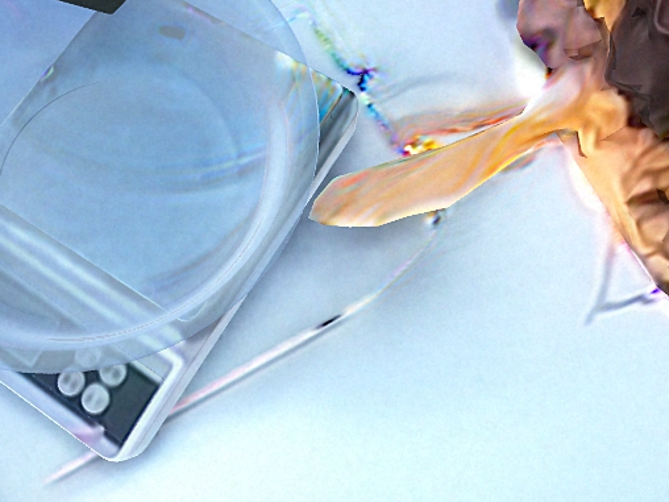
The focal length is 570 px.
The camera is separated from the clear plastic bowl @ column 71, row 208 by 26.7 cm.
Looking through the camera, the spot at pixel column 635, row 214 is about 31.6 cm away.
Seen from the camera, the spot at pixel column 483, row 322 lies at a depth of 30.5 cm.
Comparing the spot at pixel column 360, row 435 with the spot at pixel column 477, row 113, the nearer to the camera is the spot at pixel column 360, row 435.
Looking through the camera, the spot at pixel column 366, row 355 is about 29.7 cm away.
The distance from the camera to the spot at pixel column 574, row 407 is 29.7 cm.
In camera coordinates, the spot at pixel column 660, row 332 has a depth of 30.9 cm.
